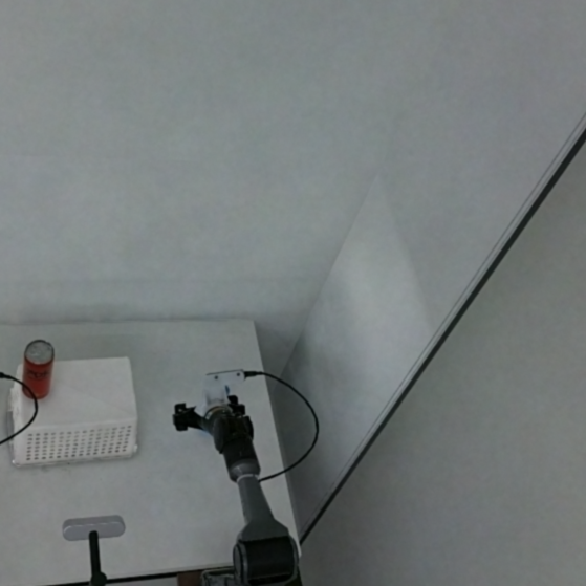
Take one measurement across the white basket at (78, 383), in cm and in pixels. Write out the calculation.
Real size ≈ 21.9 cm
Edge pixels: (66, 360), (76, 462)
Size in pixels = √((76 - 66)² + (462 - 360)²) = 102 px
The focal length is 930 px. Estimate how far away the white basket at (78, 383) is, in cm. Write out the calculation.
Depth = focal length · real size / size in pixels = 930 · 21.9 / 102 = 199.7 cm
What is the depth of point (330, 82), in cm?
171.6
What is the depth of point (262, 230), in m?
2.037
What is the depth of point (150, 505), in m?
1.965
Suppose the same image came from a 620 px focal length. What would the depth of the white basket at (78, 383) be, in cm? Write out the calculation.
Depth = focal length · real size / size in pixels = 620 · 21.9 / 102 = 133.1 cm
